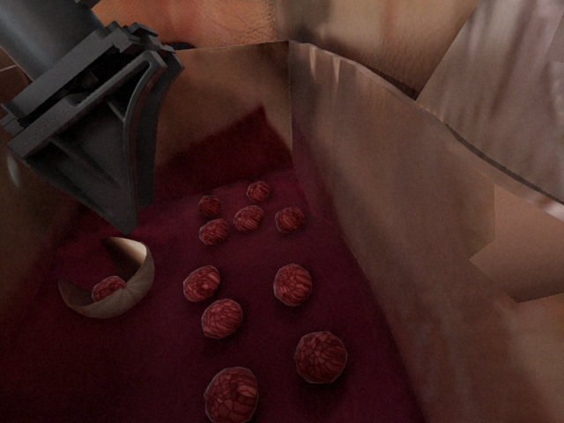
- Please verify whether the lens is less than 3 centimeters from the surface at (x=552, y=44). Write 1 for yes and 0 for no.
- 0
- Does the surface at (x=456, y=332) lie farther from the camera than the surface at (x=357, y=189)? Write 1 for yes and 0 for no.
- 0
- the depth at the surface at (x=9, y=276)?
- 26.9 centimeters.
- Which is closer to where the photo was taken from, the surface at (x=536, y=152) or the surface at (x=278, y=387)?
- The surface at (x=536, y=152).
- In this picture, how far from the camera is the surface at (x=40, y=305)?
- 29.1 centimeters.
